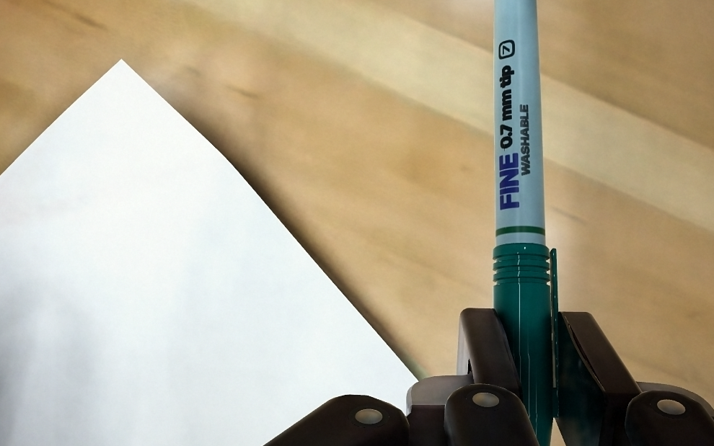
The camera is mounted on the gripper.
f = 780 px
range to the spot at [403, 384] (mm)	247
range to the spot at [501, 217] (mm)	166
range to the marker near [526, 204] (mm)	164
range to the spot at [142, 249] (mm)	253
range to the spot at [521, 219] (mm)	164
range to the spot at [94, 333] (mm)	253
